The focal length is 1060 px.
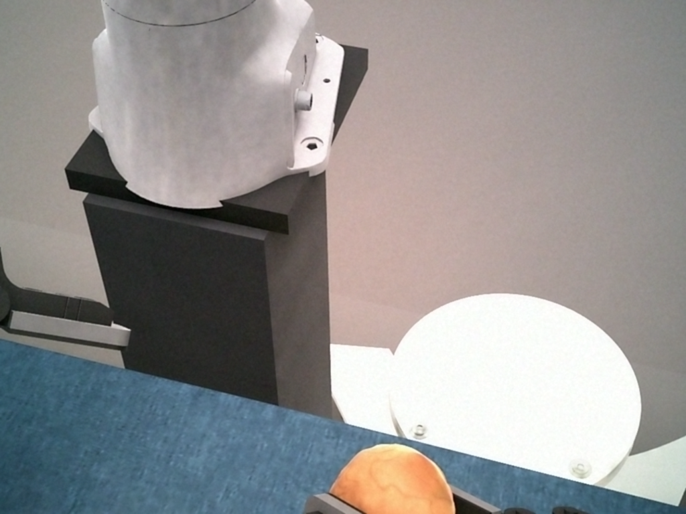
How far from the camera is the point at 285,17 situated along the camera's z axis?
2.435 feet

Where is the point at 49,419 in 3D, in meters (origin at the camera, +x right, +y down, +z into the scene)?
(-0.176, 0.098, 0.637)

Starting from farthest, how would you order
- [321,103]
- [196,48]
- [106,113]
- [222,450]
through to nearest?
[321,103], [106,113], [196,48], [222,450]

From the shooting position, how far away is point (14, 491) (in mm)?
603

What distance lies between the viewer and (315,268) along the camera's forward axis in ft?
2.992

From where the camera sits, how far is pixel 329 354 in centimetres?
104.3

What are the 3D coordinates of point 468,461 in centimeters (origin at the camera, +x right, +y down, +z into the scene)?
(7.3, 11.8, 61.4)

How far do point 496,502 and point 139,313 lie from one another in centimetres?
36.7

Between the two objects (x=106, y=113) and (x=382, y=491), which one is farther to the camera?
(x=106, y=113)

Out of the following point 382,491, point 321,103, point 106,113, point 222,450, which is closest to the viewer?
point 382,491

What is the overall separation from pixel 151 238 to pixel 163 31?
0.579 ft

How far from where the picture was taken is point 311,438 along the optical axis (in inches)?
24.66

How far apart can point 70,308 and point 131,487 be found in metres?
0.302

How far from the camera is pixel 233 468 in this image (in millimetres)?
612

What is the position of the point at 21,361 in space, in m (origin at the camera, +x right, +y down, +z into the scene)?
(-0.202, 0.066, 0.668)

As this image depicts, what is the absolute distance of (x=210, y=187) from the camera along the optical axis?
0.736 m

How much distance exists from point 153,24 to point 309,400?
44.7 cm

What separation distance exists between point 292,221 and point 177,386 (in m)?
0.155

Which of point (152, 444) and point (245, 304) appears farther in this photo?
point (245, 304)

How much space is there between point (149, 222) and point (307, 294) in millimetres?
183

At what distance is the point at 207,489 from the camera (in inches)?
23.74

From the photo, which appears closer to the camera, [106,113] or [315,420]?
[315,420]

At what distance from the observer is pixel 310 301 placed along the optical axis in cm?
91.8
